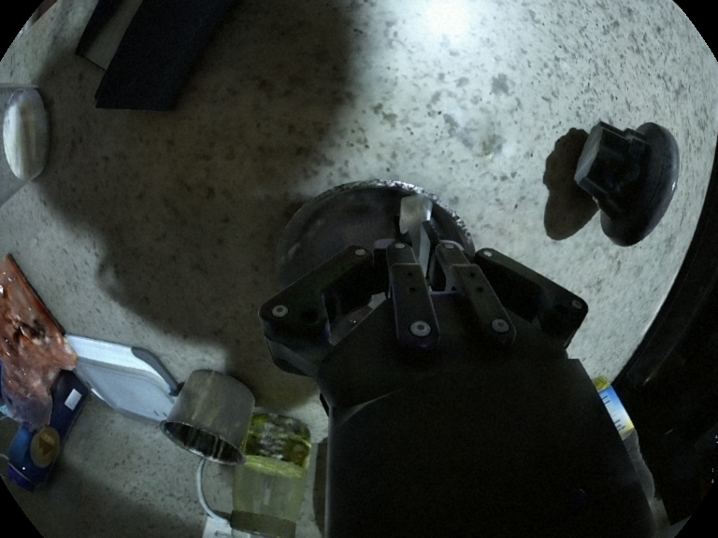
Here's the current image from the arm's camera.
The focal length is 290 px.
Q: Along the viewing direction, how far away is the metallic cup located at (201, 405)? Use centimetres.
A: 23.6
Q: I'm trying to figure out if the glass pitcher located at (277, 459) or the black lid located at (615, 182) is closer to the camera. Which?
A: black lid
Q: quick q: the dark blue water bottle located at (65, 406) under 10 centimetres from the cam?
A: no
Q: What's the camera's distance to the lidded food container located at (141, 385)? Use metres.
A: 0.304
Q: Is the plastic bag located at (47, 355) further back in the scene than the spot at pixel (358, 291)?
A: yes
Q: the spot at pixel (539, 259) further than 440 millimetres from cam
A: no
